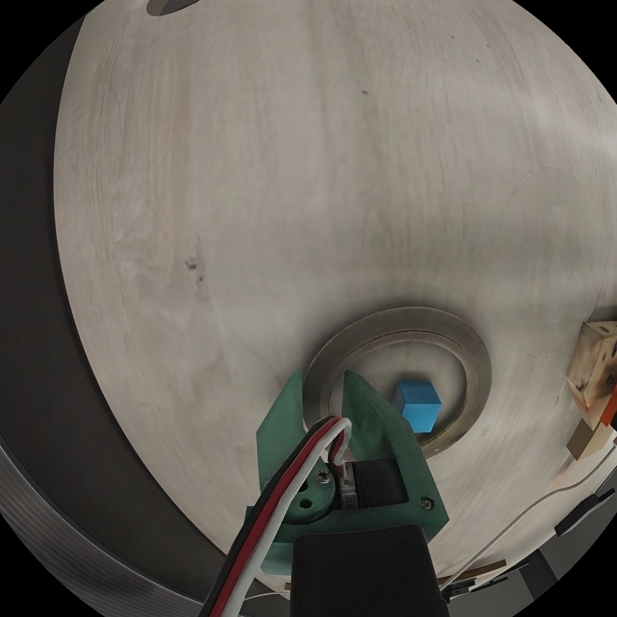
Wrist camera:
sensor-to-spot at pixel [337, 129] distance ... 3.6 in.
the grey ring near [318, 390] distance from lens ... 4.7 in.
sensor-to-spot at pixel [181, 529] distance ... 8.3 in.
the spot at pixel [477, 88] z-depth ... 2.8 in.
shallower of the spot at pixel [447, 289] and the spot at pixel [242, 430] ... The spot at pixel [447, 289].
range to the spot at pixel [231, 151] ... 3.9 in.
the spot at pixel [495, 323] distance from lens ... 4.2 in.
